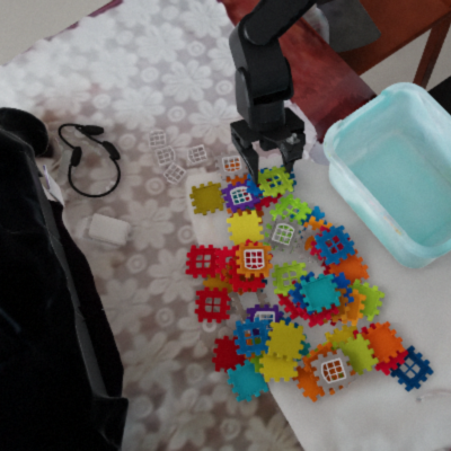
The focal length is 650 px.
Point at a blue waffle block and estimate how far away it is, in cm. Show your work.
Position in the image: (329, 255)
Edge pixels: (325, 230), (343, 260)
Apparent span = √((343 - 325)² + (260 - 230)²) = 35 px
Real span ≈ 5.5 cm
Distance = focal length × real span / apparent span = 650 × 5.5 / 35 = 102.1 cm
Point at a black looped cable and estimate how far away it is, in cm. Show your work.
Position in the image: (83, 130)
Edge pixels: (71, 163), (119, 152)
Apparent span = √((119 - 71)² + (163 - 152)²) = 49 px
Real span ≈ 8.4 cm
Distance = focal length × real span / apparent span = 650 × 8.4 / 49 = 111.4 cm
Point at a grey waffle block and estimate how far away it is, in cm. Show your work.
Position in the image: (323, 380)
Edge pixels: (327, 352), (339, 389)
Apparent span = √((339 - 327)² + (389 - 352)²) = 39 px
Real span ≈ 5.4 cm
Distance = focal length × real span / apparent span = 650 × 5.4 / 39 = 90.0 cm
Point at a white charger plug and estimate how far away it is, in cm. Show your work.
Position in the image: (100, 222)
Edge pixels: (90, 224), (127, 234)
Apparent span = √((127 - 90)² + (234 - 224)²) = 38 px
Real span ≈ 6.5 cm
Distance = focal length × real span / apparent span = 650 × 6.5 / 38 = 111.2 cm
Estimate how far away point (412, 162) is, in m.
1.088
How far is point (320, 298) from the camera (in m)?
0.974
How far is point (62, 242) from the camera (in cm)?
96.8
